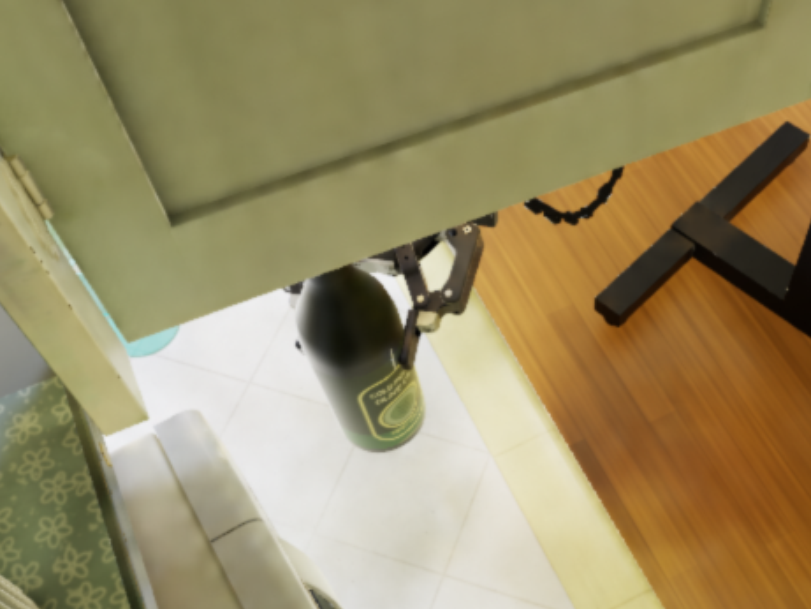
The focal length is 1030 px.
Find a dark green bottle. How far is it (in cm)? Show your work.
Pixel: (356, 372)
Opposite edges: (315, 377), (402, 345)
Size in pixels = sqrt((402 - 315)**2 + (377 - 345)**2) = 93 px
Physical size ~ 6.1 cm
Depth = focal length * physical size / size in pixels = 1030 * 6.1 / 93 = 67.6 cm
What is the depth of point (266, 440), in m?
0.85
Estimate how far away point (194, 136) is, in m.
0.42
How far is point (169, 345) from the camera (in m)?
0.90
